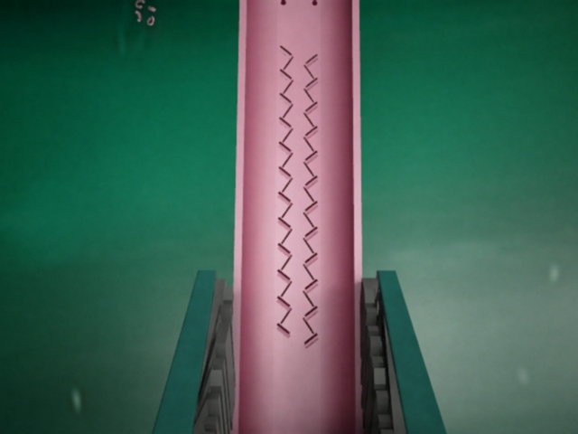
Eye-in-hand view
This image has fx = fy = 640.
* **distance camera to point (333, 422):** 0.142 m.
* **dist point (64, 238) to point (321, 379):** 0.194 m.
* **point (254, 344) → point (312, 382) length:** 0.016 m.
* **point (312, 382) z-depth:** 0.145 m.
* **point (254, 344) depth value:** 0.144 m.
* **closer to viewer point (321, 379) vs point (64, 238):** Point (321, 379).
